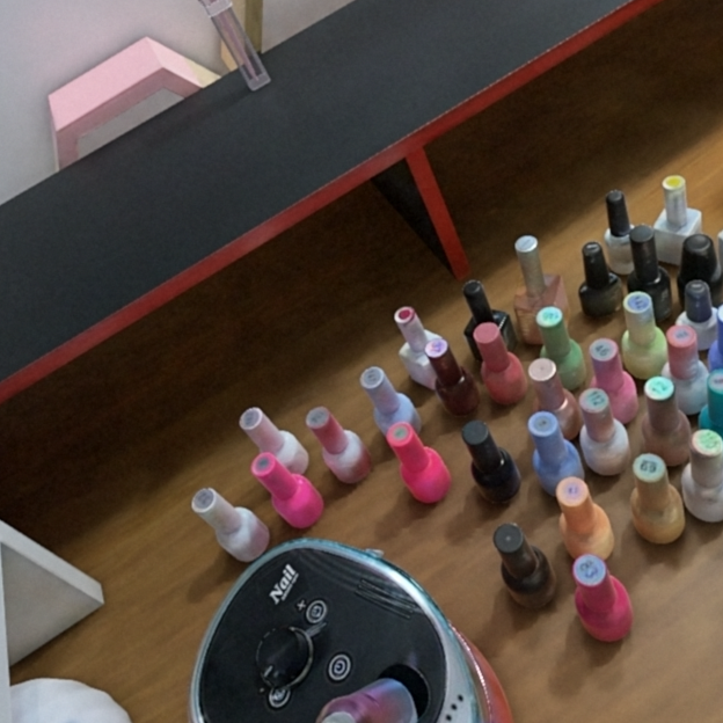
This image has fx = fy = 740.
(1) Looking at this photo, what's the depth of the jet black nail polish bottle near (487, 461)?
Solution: Roughly 50.3 cm
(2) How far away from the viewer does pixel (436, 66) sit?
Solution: Roughly 59.5 cm
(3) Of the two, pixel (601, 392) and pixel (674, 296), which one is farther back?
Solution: Pixel (674, 296)
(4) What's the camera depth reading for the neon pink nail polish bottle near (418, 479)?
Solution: Roughly 53.6 cm
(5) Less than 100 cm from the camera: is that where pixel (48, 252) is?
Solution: Yes
